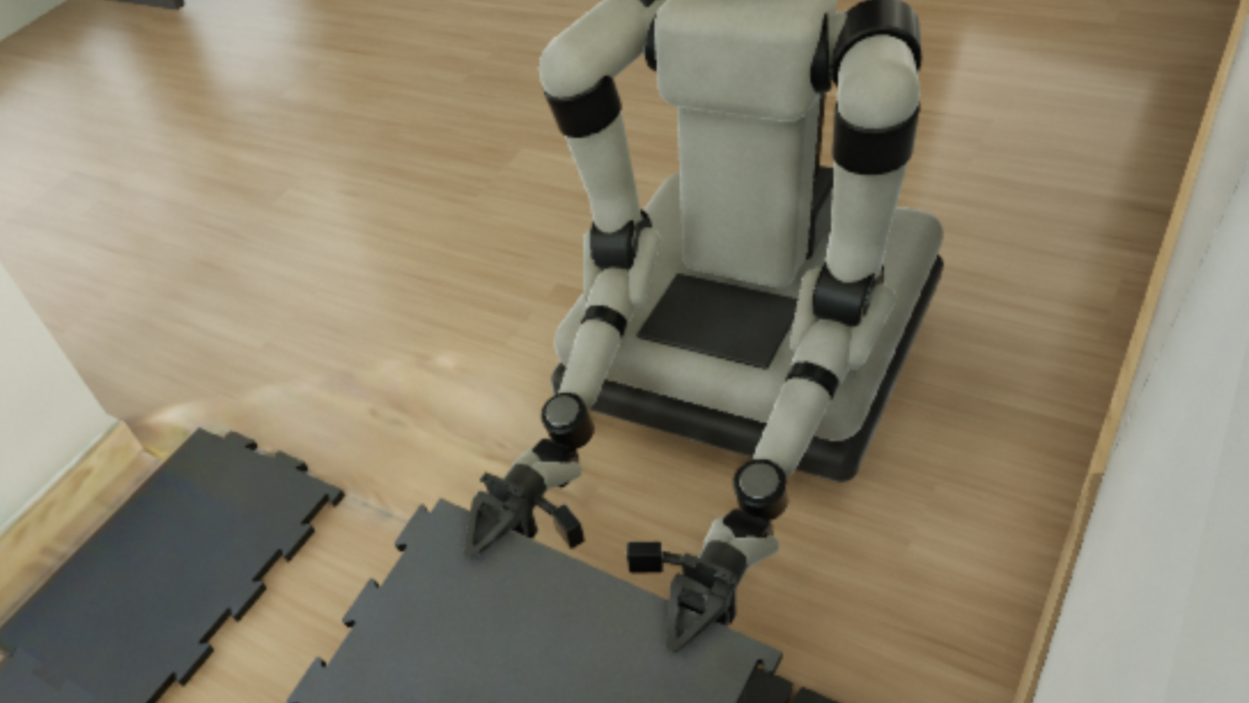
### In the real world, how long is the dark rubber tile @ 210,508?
Roughly 46 cm

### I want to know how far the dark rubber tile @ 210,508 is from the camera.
Roughly 158 cm

